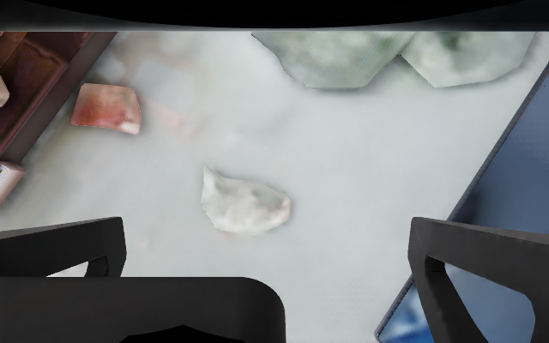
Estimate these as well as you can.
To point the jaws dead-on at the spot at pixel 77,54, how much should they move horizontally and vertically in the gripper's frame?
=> 10.4 cm to the left and 4.6 cm up
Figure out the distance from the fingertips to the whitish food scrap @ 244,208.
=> approx. 12.6 cm
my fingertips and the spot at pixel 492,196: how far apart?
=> approx. 19.4 cm
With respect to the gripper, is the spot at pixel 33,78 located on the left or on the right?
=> left
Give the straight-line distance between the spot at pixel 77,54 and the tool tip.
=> approx. 16.6 cm
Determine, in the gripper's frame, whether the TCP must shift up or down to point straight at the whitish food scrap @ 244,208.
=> down
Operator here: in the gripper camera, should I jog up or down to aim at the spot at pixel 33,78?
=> up
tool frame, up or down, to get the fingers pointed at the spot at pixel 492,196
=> down
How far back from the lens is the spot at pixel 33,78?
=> approx. 23.1 cm
